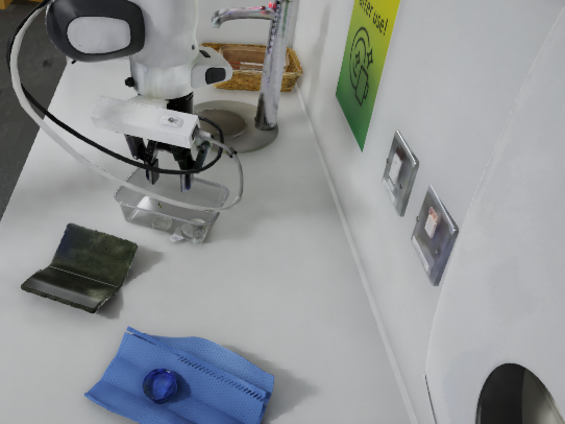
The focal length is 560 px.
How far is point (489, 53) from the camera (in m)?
0.538
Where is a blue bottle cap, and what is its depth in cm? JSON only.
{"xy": [165, 385], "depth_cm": 66.8}
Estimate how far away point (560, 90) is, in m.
0.246
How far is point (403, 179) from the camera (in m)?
0.717
